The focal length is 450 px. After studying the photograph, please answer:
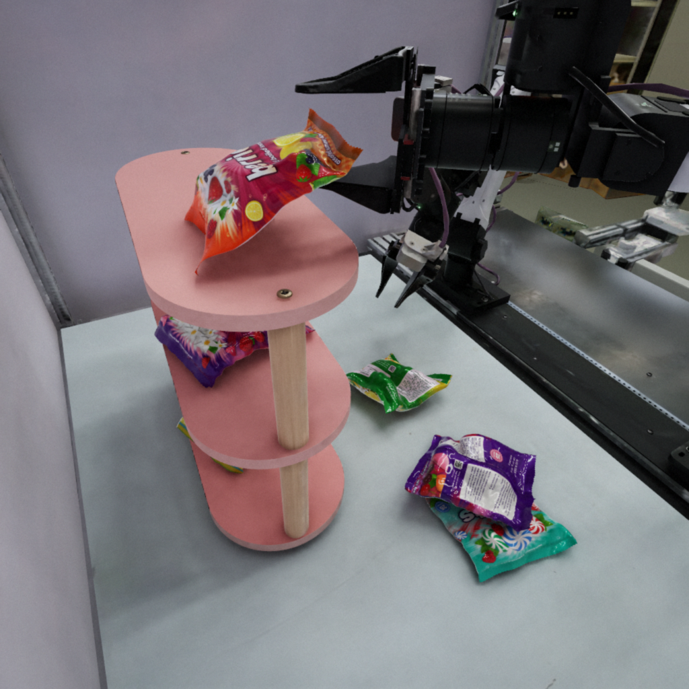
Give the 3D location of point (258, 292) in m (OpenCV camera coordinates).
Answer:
(-0.066, -0.040, 0.345)

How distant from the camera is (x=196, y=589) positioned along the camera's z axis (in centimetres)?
52.2

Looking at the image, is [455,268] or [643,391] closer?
[643,391]

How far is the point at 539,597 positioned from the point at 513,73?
541 millimetres

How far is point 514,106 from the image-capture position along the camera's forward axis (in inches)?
13.77

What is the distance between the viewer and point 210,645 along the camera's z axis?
479 mm

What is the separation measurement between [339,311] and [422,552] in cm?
52.2

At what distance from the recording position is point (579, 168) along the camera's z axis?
1.143 ft

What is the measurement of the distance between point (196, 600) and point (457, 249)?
742 mm

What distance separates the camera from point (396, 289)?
102.9cm

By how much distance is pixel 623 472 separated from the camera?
2.185ft

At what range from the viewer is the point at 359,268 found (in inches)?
43.24

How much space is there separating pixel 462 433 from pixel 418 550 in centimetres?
20.9

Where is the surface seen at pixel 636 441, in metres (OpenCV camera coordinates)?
(0.458, 0.152, 0.711)

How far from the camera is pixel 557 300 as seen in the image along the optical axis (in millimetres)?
1019

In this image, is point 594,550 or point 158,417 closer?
point 594,550

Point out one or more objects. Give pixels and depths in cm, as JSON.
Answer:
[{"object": "purple candy bag", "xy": [498, 467], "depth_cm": 59.6}, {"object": "green yellow candy bag", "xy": [393, 393], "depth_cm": 70.2}]
